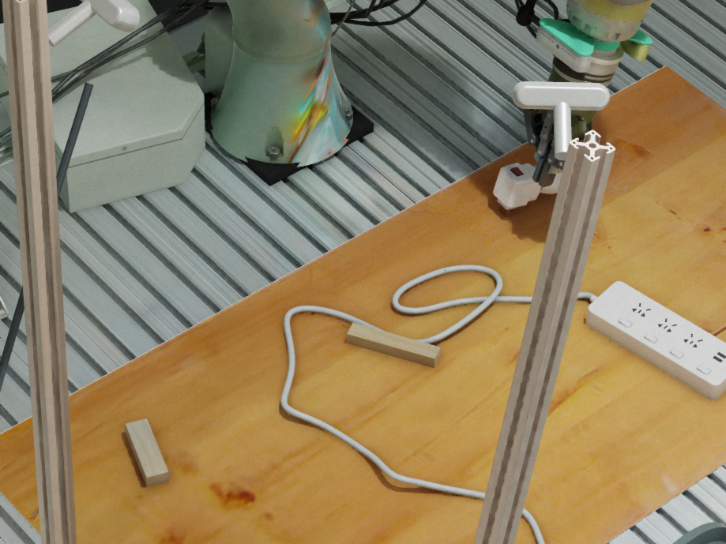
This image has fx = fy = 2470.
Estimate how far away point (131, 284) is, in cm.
325.1
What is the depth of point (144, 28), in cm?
336.4
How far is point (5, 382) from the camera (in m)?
3.11
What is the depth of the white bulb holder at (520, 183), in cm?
336.8
